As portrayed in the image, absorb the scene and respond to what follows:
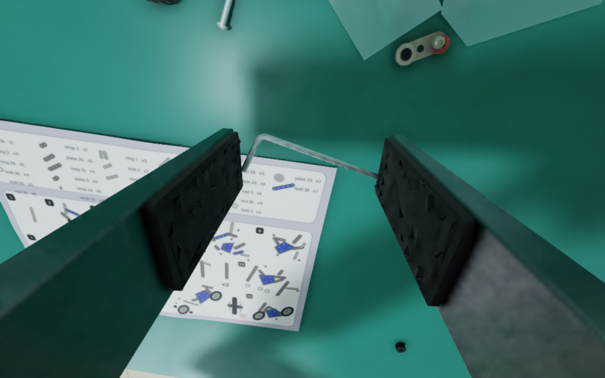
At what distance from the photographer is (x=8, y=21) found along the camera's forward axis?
0.410 feet

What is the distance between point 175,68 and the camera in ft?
0.432

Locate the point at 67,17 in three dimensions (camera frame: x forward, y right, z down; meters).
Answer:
(0.123, -0.119, -0.087)

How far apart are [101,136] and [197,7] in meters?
0.096

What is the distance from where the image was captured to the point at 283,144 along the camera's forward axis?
0.283 feet

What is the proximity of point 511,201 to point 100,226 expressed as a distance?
0.683 feet

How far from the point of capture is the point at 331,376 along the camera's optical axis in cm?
26.8

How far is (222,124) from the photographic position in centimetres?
14.5

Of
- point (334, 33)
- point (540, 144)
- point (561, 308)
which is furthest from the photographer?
point (540, 144)

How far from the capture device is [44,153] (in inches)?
6.13

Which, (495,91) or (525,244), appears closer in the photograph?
(525,244)

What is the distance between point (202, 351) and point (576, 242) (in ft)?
1.113

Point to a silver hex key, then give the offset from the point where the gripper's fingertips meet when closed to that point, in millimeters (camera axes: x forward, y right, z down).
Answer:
(264,137), offset (-6, -16, -8)

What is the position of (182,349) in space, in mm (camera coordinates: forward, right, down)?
(256, -127, 170)

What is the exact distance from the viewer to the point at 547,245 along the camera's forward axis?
3.4 cm

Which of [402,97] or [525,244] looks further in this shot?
[402,97]

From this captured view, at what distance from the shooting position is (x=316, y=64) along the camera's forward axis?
12.8cm

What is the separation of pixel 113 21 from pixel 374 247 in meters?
0.206
